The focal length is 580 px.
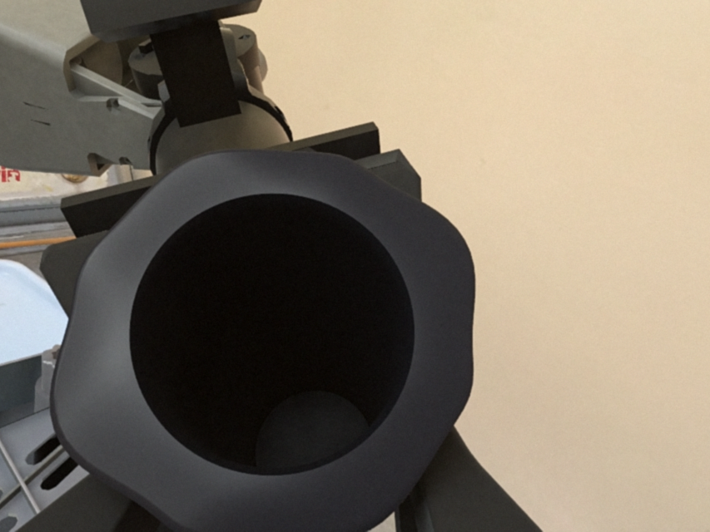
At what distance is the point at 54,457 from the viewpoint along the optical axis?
0.958 ft

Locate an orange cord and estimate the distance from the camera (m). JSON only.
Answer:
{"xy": [40, 242], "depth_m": 0.930}

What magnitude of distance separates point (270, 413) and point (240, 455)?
2.6 centimetres

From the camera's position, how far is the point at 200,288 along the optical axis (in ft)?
0.263

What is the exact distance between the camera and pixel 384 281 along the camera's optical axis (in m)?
0.075

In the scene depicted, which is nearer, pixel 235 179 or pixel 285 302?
pixel 235 179

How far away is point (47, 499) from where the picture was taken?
276 mm

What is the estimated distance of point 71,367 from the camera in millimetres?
64

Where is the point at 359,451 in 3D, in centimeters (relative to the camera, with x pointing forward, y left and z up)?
(6.4, 0.0, -2.0)

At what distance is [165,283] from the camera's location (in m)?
0.071

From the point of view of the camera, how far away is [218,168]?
7.3cm

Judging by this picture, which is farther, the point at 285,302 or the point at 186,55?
the point at 186,55

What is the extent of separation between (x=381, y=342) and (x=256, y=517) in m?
0.036

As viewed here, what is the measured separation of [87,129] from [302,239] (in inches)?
9.11

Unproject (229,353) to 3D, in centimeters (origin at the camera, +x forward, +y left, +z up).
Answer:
(10.1, 2.2, -1.5)

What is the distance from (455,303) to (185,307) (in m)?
0.036

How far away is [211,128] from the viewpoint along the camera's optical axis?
0.213 m

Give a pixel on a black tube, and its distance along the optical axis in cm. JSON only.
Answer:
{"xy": [249, 315], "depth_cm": 9.7}

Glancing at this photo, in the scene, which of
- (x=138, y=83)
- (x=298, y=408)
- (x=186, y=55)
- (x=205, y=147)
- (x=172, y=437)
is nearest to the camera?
(x=172, y=437)
